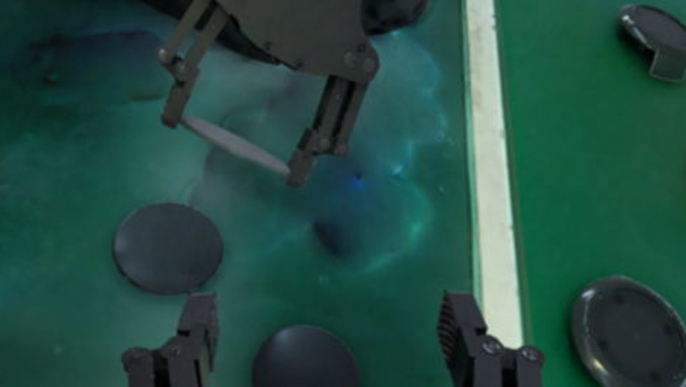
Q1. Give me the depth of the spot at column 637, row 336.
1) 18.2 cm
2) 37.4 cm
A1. 2) 37.4 cm

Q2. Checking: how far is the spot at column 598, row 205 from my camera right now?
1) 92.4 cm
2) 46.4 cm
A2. 2) 46.4 cm

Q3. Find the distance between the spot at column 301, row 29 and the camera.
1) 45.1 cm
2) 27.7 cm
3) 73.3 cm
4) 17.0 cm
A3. 2) 27.7 cm

